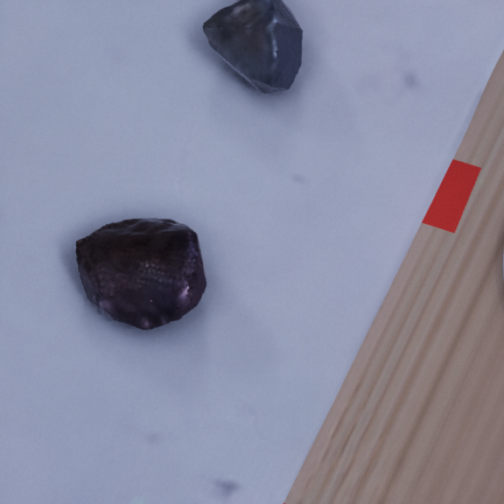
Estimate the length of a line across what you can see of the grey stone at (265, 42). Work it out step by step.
Real size ~ 2.3 cm
Endpoints: (229, 6), (297, 74)
Size in the image = sqrt((297 - 229)**2 + (74 - 6)**2) = 96 px
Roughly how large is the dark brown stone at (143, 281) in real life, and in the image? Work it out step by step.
Real size ~ 2.6 cm
Endpoints: (131, 218), (152, 328)
Size in the image = sqrt((152 - 131)**2 + (328 - 218)**2) = 112 px
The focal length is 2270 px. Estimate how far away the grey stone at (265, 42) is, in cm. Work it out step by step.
Depth = focal length * real size / size in the image = 2270 * 2.3 / 96 = 54.4 cm
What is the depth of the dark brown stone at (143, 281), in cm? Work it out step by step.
Depth = focal length * real size / size in the image = 2270 * 2.6 / 112 = 52.7 cm
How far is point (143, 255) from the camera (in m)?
0.51
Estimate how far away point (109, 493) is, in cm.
49.5
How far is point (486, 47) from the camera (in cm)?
57.0
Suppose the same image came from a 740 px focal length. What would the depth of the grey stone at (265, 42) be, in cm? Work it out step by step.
Depth = focal length * real size / size in the image = 740 * 2.3 / 96 = 17.7 cm
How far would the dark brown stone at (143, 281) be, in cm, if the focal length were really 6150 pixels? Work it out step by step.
Depth = focal length * real size / size in the image = 6150 * 2.6 / 112 = 142.8 cm
